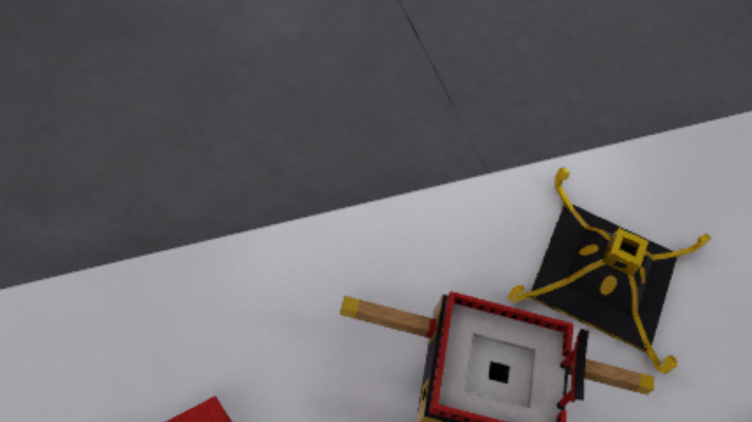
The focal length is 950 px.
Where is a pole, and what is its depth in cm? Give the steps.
Location: (407, 317)
Edge pixels: (341, 305), (436, 329)
Span in the image = √((436 - 341)² + (329 - 305)²) = 98 px
True span ≈ 8.3 cm
Distance = focal length × true span / span in the image = 950 × 8.3 / 98 = 80.5 cm
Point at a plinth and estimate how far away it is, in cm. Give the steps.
Location: (498, 359)
Edge pixels: (426, 359), (583, 398)
Span in the image = √((583 - 426)² + (398 - 359)²) = 162 px
True span ≈ 13.3 cm
Distance = focal length × true span / span in the image = 950 × 13.3 / 162 = 78.0 cm
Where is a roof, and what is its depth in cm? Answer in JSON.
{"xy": [595, 270], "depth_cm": 92.2}
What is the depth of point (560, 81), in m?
2.201
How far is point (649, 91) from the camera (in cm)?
223.8
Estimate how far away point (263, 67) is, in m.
2.061
